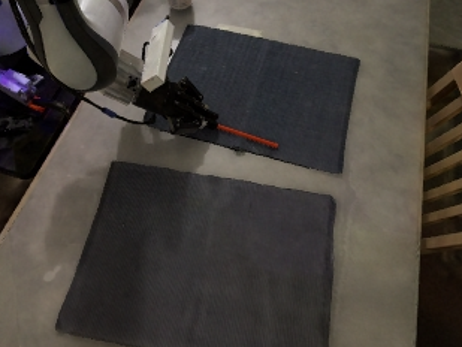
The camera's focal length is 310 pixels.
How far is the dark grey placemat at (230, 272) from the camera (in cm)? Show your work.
Actual size ≈ 44.5 cm
Edge pixels: (85, 244), (331, 293)
Size in pixels = sqrt((331 - 85)^2 + (293 - 244)^2) = 251 px
Depth = focal length * actual size / size in pixels = 310 * 44.5 / 251 = 55.0 cm
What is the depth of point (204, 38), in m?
0.77
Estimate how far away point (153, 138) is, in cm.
65.8
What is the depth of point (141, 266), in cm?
54.6
